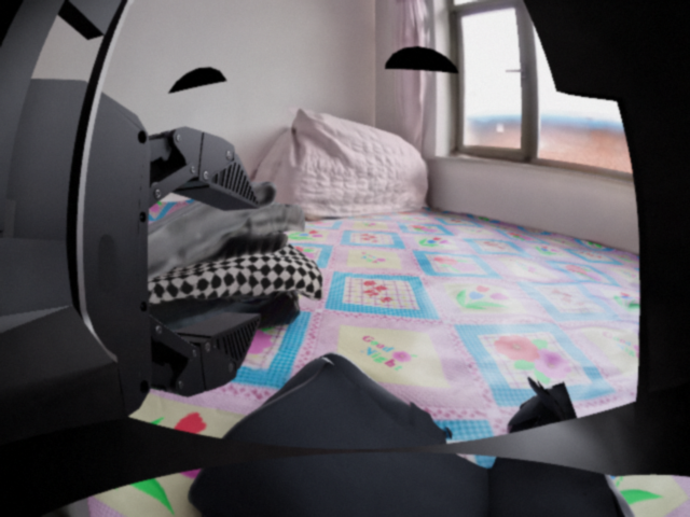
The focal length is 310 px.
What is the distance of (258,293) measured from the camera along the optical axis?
0.434 meters

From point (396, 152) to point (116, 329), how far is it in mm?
1800

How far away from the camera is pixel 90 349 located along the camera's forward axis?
0.059ft

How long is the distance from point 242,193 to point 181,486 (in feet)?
0.858

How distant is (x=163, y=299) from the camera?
36.0 centimetres

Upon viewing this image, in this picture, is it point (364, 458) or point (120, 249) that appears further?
point (364, 458)

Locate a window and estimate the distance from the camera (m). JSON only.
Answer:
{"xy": [532, 127], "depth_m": 1.529}

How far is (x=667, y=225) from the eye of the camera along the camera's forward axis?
0.011 metres

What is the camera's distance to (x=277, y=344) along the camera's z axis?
0.438 meters

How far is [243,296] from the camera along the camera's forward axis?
0.432m

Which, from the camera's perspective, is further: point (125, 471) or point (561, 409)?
point (561, 409)

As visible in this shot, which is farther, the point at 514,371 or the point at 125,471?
the point at 514,371

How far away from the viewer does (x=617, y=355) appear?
0.375m

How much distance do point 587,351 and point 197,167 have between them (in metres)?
0.599

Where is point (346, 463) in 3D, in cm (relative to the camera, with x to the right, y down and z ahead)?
(0.1, 15.8, 20.1)

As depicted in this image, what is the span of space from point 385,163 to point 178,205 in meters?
1.153

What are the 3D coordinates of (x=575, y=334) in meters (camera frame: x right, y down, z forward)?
(0.432, 0.143, 0.454)

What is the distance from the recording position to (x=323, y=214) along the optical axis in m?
1.445
